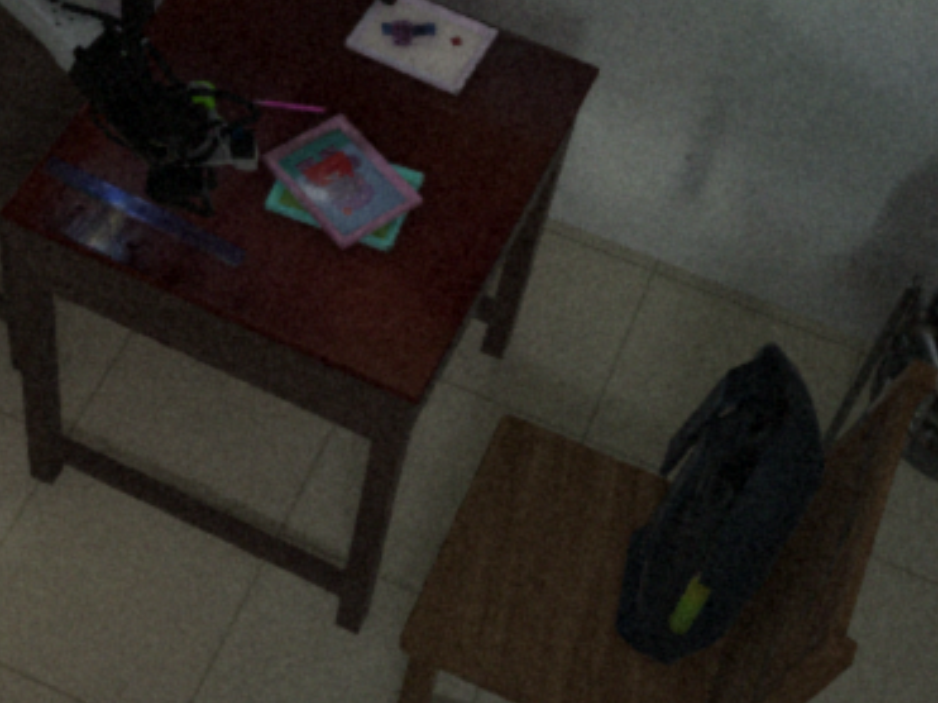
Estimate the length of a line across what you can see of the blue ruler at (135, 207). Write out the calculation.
True size ≈ 31.0 cm
Opposite edges: (46, 163), (242, 259)
Apparent size = √((242 − 46)² + (259 − 163)²) = 218 px
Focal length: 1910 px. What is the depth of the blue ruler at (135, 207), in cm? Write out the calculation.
Depth = focal length × true size / apparent size = 1910 × 31.0 / 218 = 271.6 cm
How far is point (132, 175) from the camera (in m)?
2.627
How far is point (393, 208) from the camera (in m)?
2.600
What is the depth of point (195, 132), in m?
2.270
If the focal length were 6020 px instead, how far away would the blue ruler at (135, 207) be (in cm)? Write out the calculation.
Depth = focal length × true size / apparent size = 6020 × 31.0 / 218 = 856.1 cm
